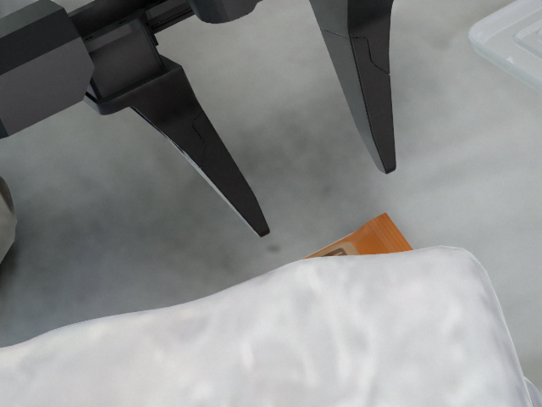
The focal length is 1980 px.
Work out which of the spot at pixel <132, 19> and the spot at pixel <494, 394> is closer to the camera.
The spot at pixel <494, 394>
What distance separates the spot at pixel <494, 394> from the spot at pixel <278, 275>?
0.065 metres
What's the straight distance from the spot at pixel <16, 69> over to the spot at pixel <152, 325>?
0.136 metres
The spot at pixel <16, 69> is it farther from camera than the spot at pixel <278, 275>?
Yes
Need depth of the spot at pixel <23, 11> from the camera.
0.649 metres
